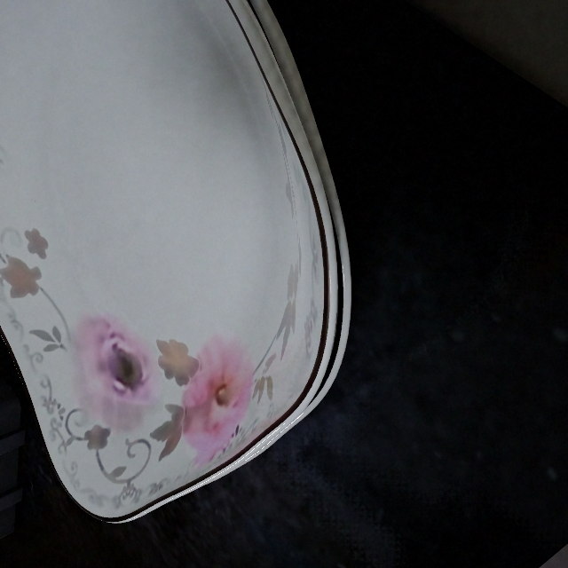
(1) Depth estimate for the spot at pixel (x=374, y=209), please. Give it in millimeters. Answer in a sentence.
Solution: The distance between the lens and the spot at pixel (x=374, y=209) is 173 mm.
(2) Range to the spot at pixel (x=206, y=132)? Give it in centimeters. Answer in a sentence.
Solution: The spot at pixel (x=206, y=132) has a depth from the camera of 18.4 cm.
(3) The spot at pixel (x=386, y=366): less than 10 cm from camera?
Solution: No.
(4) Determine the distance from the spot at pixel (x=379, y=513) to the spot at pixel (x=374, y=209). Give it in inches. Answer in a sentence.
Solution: The spot at pixel (x=379, y=513) and the spot at pixel (x=374, y=209) sit about 3.7 in from each other.
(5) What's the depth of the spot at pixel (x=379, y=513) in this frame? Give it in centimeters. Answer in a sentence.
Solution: Relative to the camera, the spot at pixel (x=379, y=513) sits at a depth of 20.0 cm.
